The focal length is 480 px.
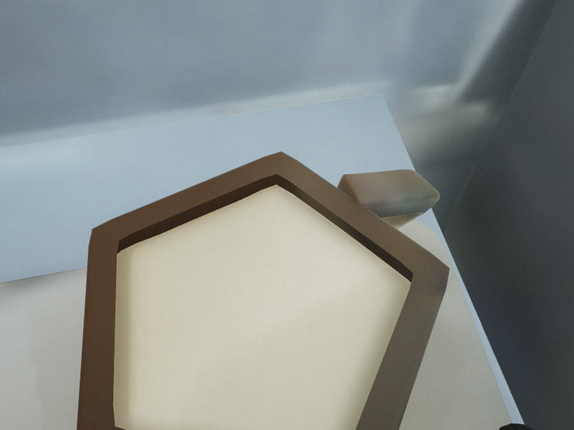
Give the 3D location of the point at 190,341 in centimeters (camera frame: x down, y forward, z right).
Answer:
(3.1, 11.5, -2.3)

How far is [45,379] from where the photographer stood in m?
0.174

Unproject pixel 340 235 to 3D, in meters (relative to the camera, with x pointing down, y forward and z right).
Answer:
(0.006, 0.134, 0.015)

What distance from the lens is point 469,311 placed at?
7.47 inches

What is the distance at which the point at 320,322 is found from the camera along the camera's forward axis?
0.117 m

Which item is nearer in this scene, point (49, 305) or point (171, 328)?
point (171, 328)

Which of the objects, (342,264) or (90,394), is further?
(342,264)

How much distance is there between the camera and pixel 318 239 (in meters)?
0.132

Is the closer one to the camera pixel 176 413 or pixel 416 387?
pixel 176 413

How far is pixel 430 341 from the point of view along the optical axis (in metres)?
0.182

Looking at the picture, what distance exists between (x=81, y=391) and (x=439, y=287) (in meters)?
0.086

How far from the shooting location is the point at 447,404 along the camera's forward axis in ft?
0.554

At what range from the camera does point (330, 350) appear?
11.3 centimetres

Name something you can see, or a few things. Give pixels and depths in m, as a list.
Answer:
- brown mug [247,314]: 0.118 m

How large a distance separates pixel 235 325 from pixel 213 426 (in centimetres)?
2.4

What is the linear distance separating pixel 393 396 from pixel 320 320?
0.024m

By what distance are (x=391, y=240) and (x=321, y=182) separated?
26 millimetres

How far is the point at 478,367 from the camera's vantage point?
17.6 cm
